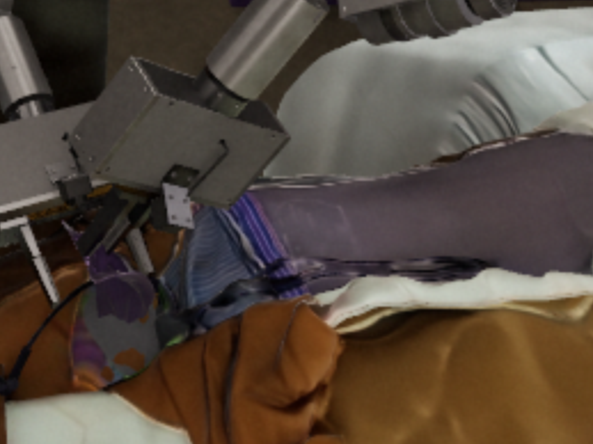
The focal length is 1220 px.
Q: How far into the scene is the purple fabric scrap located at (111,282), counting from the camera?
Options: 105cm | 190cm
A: 105cm
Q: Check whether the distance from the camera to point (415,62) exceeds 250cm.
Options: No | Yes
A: No
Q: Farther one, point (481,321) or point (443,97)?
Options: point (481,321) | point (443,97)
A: point (443,97)
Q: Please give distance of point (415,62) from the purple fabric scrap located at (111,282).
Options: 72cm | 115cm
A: 72cm
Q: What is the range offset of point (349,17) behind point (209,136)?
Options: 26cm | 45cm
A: 26cm
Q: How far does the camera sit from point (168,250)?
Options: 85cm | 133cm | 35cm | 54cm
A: 133cm
